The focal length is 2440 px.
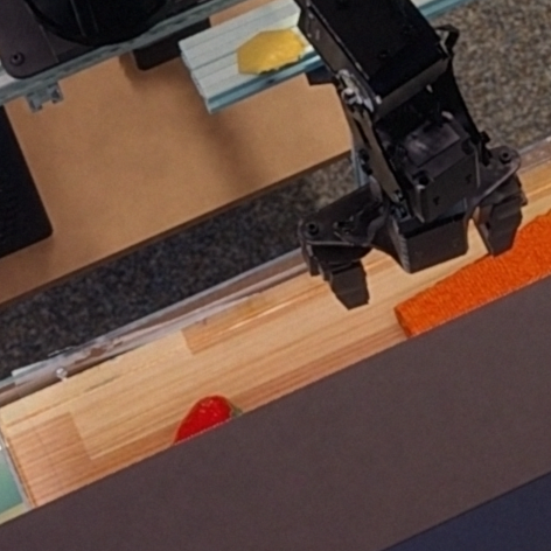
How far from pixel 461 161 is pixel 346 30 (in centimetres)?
7.2

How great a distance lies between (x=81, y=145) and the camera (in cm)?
170.7

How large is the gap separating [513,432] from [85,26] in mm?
621

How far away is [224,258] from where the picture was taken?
1851 millimetres

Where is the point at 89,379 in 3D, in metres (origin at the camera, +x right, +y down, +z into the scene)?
(-0.095, 0.053, 1.257)

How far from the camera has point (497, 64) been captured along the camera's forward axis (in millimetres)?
1896

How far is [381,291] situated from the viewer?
1.26 meters

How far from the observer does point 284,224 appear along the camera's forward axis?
6.094 ft

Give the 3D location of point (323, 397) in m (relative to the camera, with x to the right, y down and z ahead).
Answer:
(0.015, 0.037, 0.737)

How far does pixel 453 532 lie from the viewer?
2.403ft

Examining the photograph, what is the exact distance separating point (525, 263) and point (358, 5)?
0.36 meters

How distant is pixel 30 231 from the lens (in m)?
1.66

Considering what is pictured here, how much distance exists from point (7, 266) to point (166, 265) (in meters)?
0.20

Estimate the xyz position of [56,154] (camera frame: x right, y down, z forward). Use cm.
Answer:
(-15.2, -8.4, 170.6)

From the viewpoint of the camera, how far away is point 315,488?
726 mm

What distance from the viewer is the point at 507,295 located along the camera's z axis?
0.74m
